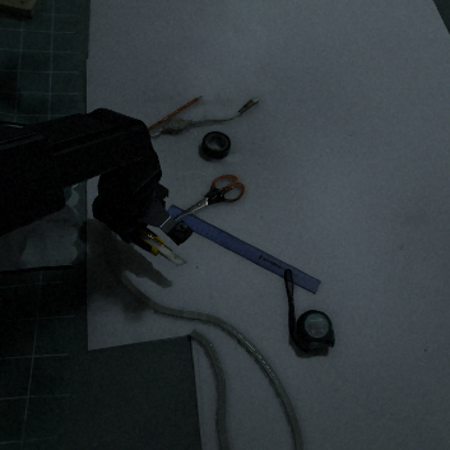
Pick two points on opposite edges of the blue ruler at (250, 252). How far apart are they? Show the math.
Real size ≈ 28.3 cm
Opposite edges: (182, 217), (318, 287)
Size in the image = √((318 − 182)² + (287 − 217)²) = 153 px
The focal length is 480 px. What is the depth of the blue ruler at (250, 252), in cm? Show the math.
Depth = focal length × real size ÷ size in the image = 480 × 28.3 ÷ 153 = 88.8 cm
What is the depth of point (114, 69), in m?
1.028
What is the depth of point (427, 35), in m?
1.337
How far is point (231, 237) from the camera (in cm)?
88.8
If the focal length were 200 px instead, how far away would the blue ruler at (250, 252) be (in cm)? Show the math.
Depth = focal length × real size ÷ size in the image = 200 × 28.3 ÷ 153 = 37.0 cm
